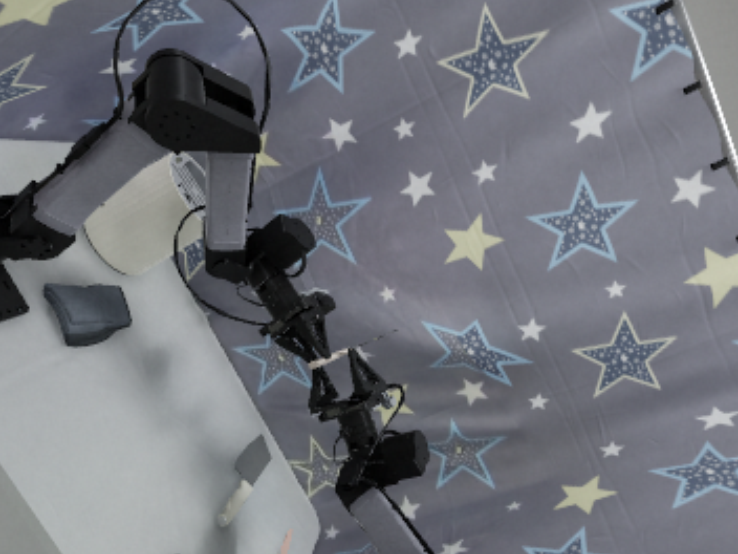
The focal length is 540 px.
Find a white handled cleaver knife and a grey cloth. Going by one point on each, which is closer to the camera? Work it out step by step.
White handled cleaver knife: pixel (252, 460), depth ≈ 112.4 cm
Grey cloth: pixel (76, 313), depth ≈ 80.6 cm
Depths: 80.6 < 112.4
Closer: grey cloth
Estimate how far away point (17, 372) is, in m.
0.719
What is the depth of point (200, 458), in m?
0.986
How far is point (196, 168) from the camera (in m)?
0.985
